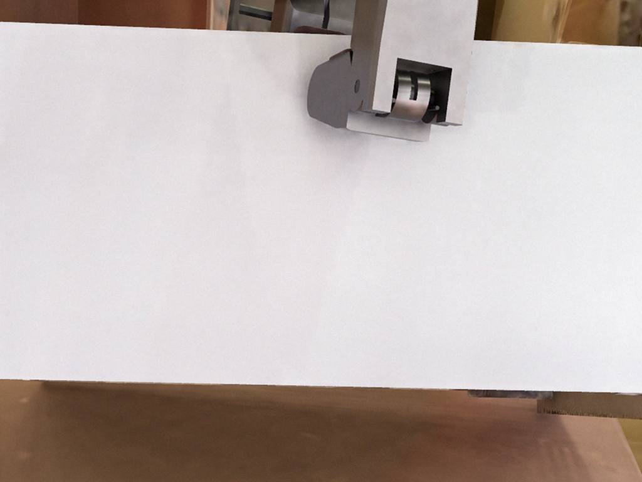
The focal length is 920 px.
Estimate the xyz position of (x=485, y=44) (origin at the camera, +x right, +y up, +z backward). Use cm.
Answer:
(7.1, 8.5, -39.8)

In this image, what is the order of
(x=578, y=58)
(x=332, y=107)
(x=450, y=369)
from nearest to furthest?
(x=332, y=107) → (x=450, y=369) → (x=578, y=58)

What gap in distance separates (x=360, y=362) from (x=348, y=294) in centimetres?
2.8

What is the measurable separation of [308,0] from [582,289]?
0.575 feet

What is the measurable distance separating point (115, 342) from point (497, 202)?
16.7cm

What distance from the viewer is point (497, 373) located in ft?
1.228

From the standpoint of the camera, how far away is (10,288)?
0.370m

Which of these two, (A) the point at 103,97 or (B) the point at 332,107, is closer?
(B) the point at 332,107

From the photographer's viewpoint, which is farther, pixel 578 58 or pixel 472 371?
pixel 578 58

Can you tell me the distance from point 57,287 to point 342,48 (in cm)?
15.4

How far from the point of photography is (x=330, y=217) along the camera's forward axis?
1.251 feet

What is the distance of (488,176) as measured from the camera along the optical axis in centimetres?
38.8

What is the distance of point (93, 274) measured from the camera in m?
0.372

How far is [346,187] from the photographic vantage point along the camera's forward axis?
38.4cm

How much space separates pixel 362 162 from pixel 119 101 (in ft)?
0.343

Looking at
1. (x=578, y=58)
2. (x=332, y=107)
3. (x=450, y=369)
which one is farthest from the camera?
(x=578, y=58)

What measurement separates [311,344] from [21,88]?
160 millimetres

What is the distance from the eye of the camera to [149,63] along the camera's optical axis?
1.274 ft

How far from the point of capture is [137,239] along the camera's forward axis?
37.6 cm

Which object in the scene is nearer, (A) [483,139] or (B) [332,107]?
(B) [332,107]

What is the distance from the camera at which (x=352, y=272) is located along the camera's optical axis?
0.378 m

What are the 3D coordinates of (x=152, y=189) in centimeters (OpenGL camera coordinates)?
(-6.9, 2.1, -37.9)

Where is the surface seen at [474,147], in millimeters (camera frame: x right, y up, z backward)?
(65, 39, -390)
